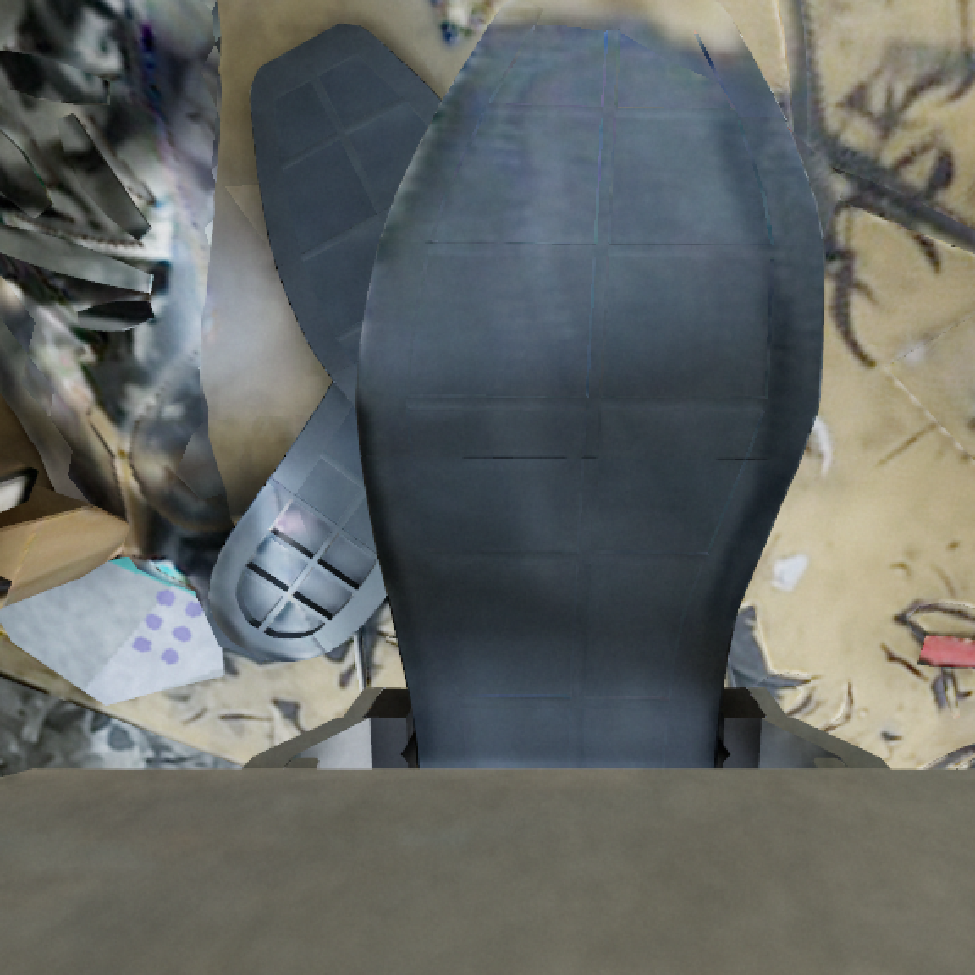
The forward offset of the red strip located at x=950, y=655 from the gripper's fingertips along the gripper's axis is 0.13 m.
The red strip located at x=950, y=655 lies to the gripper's right.
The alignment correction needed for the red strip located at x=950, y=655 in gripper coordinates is 0.19 m to the right and 0.04 m down.
